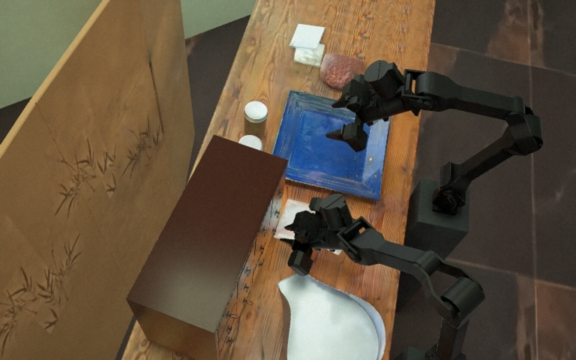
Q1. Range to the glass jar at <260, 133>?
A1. Roughly 152.8cm from the viewpoint.

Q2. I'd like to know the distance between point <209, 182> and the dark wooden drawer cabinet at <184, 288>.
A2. ~23.1cm

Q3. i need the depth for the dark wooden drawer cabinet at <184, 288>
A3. Close to 100.6cm.

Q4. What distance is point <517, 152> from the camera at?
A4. It's roughly 119.8cm from the lens.

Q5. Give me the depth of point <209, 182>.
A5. Depth: 112.6cm.

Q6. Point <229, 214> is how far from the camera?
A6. Roughly 109.3cm.

